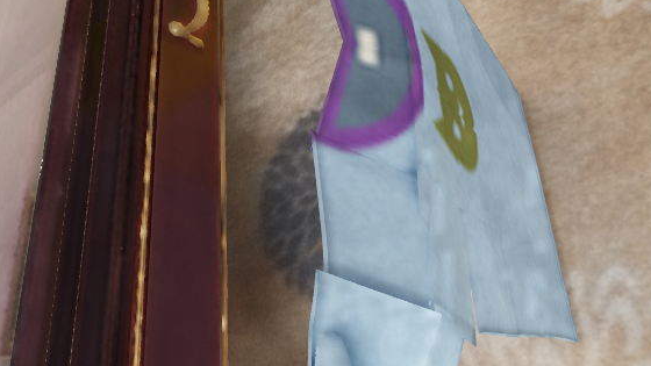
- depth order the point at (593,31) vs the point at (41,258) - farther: the point at (593,31)
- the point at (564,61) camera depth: 66.8cm
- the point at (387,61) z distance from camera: 33.0cm
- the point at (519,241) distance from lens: 45.8cm
